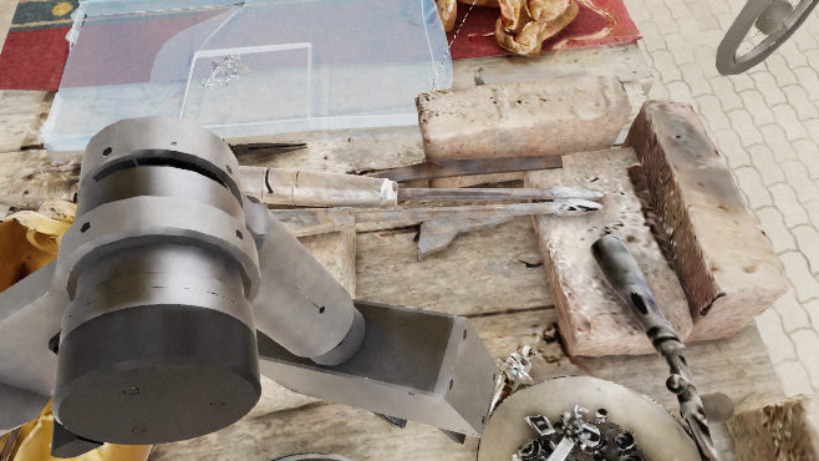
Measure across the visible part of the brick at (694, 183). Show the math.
True span ≈ 23.0 cm
Edge pixels: (668, 101), (741, 328)
Apparent span = sqrt((741 - 668)^2 + (328 - 101)^2) = 238 px
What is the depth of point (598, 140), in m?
0.598
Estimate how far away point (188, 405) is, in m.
0.153
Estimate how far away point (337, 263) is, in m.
0.517
